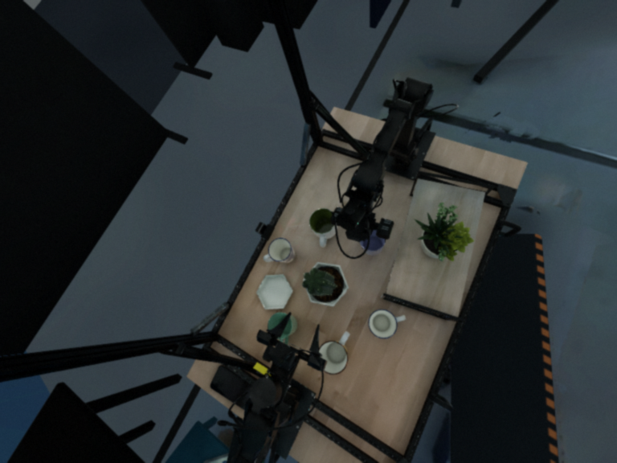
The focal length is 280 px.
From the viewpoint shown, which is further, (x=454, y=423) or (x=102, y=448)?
(x=454, y=423)

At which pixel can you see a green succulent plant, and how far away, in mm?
(451, 239), 714 mm

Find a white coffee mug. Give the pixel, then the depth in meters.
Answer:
(386, 323), 0.932 meters

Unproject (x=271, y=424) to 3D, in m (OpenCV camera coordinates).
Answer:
(-0.084, 0.432, 0.621)

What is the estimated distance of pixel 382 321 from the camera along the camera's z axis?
93.6 cm

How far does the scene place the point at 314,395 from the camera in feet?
2.944

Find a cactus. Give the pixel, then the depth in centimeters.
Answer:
(319, 289), 72.6 centimeters

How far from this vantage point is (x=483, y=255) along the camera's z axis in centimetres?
92.7

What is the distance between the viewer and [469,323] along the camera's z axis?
152.4cm

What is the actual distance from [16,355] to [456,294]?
0.964 m

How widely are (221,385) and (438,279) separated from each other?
2.691 ft

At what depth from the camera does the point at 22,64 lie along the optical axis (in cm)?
144.8

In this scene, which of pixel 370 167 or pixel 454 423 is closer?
pixel 370 167

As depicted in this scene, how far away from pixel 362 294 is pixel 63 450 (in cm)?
122.0

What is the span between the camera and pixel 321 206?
3.627 ft

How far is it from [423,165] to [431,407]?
0.810 m

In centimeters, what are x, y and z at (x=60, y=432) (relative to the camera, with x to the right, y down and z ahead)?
(-91.5, 74.0, 102.1)

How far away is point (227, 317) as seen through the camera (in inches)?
41.74

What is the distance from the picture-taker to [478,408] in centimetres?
141.3

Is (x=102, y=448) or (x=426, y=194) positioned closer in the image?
(x=426, y=194)
